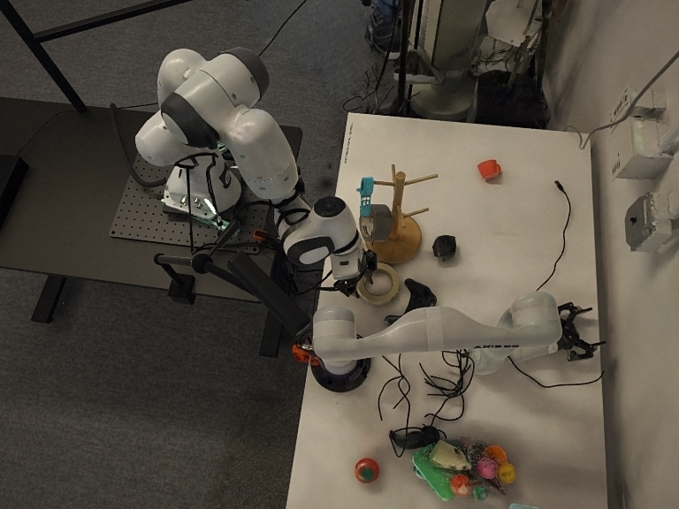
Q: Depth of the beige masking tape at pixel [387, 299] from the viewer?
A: 4.9 ft
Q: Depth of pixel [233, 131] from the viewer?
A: 3.2 ft
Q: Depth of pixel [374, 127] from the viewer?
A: 5.8 ft
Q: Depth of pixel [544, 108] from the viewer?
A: 7.0 ft
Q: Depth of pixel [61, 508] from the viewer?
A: 6.6 ft
